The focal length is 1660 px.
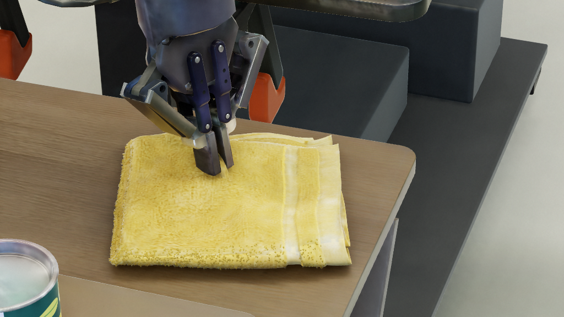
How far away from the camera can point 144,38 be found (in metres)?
1.640

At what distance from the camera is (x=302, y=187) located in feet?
4.266

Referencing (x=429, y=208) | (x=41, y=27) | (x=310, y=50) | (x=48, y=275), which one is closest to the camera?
(x=48, y=275)

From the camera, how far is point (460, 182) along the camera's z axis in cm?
229.8

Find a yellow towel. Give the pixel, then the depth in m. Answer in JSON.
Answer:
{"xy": [292, 206], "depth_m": 1.283}

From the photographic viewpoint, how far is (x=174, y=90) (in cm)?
127.1

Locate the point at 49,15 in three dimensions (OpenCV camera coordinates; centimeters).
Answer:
(-42.6, -26.2, 304.7)

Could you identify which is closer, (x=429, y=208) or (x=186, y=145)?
(x=186, y=145)

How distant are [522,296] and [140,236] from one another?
47.05 inches

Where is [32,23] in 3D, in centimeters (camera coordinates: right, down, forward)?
(-45.3, -24.5, 302.2)

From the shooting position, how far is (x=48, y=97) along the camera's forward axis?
1.456m

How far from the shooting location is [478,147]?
7.780ft

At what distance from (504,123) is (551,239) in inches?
7.42

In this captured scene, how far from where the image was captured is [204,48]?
4.146ft

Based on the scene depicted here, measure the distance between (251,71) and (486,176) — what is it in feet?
3.479

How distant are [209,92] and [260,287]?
0.162m

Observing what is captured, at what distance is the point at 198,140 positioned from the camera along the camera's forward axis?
1283 mm
